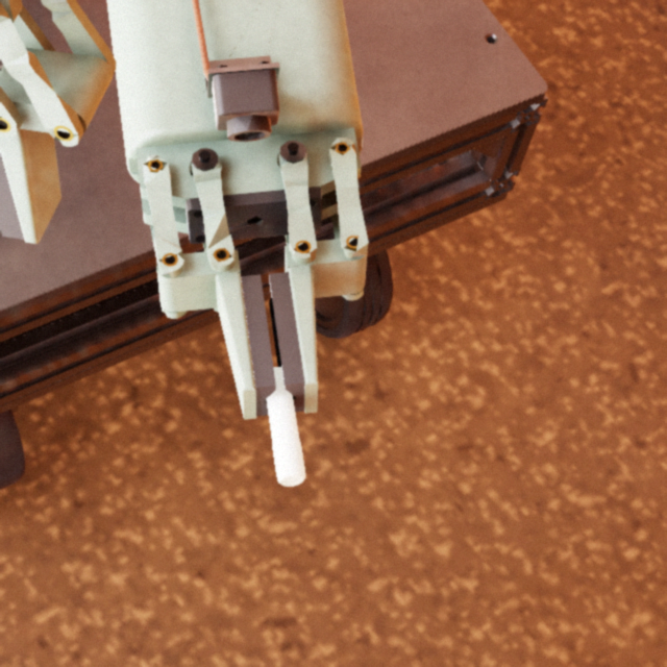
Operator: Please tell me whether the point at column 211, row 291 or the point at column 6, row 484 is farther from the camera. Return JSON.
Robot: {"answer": "point at column 6, row 484"}
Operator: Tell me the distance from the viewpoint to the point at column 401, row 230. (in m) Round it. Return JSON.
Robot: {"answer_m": 1.4}
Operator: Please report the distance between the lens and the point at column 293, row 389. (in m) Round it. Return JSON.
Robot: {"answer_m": 0.7}
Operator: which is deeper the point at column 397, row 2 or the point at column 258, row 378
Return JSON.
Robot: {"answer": "point at column 397, row 2"}
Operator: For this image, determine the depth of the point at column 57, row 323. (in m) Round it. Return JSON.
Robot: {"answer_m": 1.3}
